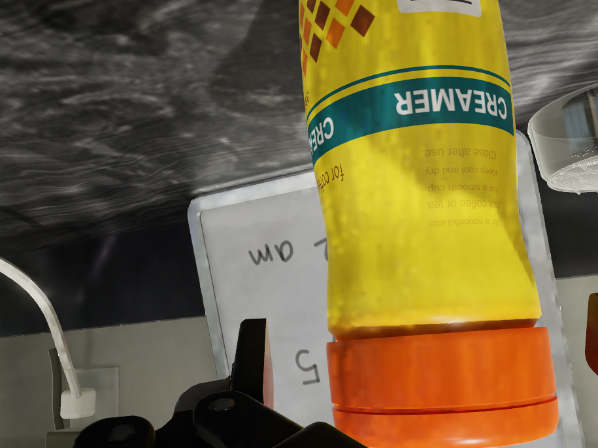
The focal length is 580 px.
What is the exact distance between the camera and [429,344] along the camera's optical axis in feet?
0.516

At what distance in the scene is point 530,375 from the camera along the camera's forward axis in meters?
0.160

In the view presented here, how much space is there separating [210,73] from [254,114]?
0.059 meters

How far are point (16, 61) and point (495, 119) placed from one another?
219mm

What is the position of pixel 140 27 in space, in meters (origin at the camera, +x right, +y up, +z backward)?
(-0.069, 0.086, -0.251)

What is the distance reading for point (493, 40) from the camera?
18.5 cm

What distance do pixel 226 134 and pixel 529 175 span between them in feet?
0.670

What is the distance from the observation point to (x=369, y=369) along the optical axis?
0.540 feet

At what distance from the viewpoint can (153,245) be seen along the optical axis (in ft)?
2.036

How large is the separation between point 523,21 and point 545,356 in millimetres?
170

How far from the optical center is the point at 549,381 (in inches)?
6.57

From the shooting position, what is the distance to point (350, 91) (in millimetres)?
180

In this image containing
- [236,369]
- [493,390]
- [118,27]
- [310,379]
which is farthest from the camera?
[310,379]

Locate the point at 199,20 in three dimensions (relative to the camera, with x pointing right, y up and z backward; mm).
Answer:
(-43, 88, -249)

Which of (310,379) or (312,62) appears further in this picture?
(310,379)

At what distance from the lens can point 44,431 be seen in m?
0.673

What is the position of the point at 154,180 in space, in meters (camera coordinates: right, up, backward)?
(-0.117, 0.035, -0.466)

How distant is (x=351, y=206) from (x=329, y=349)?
1.82 inches

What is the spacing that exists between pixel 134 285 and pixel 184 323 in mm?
71

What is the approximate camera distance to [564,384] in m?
0.392

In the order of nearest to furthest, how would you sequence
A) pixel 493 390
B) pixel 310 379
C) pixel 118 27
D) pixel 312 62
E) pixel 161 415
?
pixel 493 390
pixel 312 62
pixel 118 27
pixel 310 379
pixel 161 415

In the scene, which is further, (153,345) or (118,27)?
(153,345)

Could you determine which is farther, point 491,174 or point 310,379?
point 310,379
